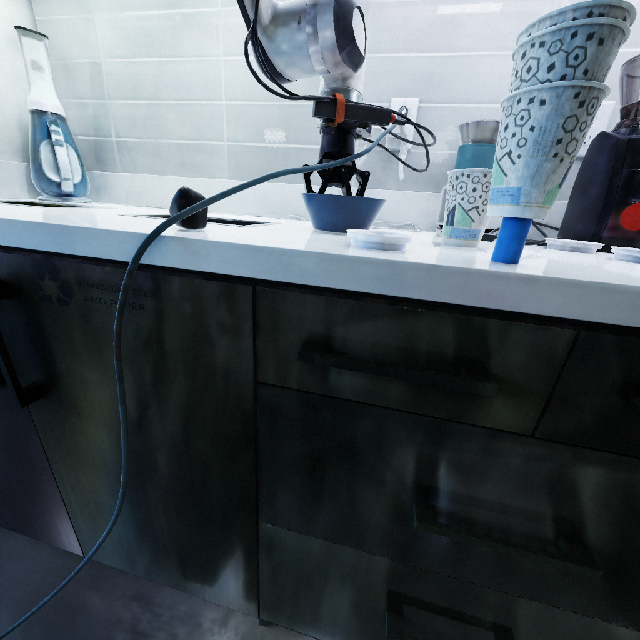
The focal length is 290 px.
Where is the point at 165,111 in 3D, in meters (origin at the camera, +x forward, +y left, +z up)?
(0.881, 0.475, 0.639)

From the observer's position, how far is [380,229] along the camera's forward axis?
78.3 centimetres

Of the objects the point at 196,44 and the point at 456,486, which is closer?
the point at 456,486

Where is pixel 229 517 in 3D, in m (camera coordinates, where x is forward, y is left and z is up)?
(0.532, 0.169, -0.365)

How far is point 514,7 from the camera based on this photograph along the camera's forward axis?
641 mm

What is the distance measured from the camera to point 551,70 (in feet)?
0.85

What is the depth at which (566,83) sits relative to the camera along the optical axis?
252 millimetres

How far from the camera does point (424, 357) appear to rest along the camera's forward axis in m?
0.34

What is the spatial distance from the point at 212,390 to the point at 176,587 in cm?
60.1

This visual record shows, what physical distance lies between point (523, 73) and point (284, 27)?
1.216 feet

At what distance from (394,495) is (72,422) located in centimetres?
58.6

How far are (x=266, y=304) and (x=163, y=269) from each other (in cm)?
16.5

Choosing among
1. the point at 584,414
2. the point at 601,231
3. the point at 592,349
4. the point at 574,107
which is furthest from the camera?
the point at 601,231

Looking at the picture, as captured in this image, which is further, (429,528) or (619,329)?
(429,528)

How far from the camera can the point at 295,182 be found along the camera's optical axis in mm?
871

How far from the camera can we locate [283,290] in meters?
0.35

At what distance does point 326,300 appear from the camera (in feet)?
1.12

